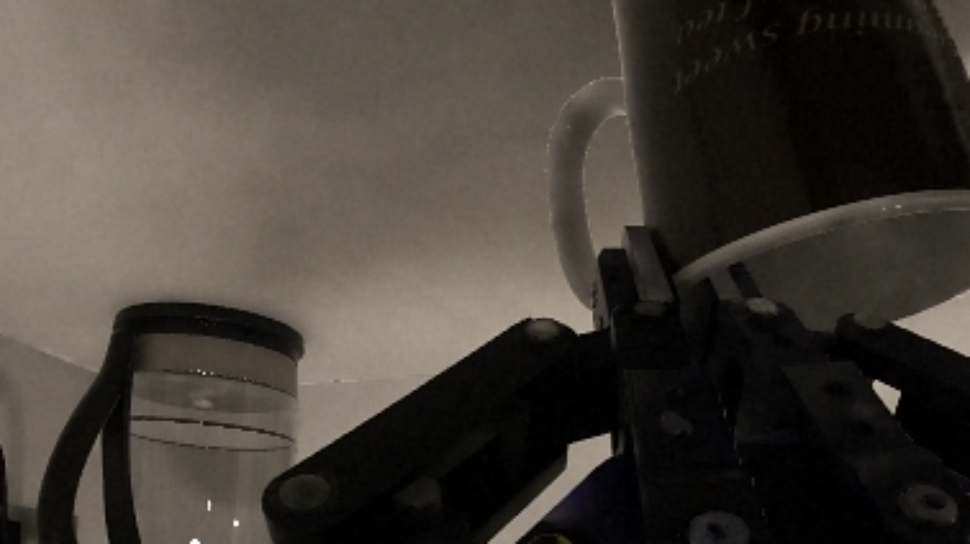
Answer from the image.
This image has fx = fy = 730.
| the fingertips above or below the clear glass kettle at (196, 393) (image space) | above |
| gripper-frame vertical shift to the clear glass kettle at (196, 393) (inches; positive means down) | 8.9 |
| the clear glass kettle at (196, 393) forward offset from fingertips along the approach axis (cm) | 23.8 |
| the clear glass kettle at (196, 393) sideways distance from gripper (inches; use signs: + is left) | 10.4 |
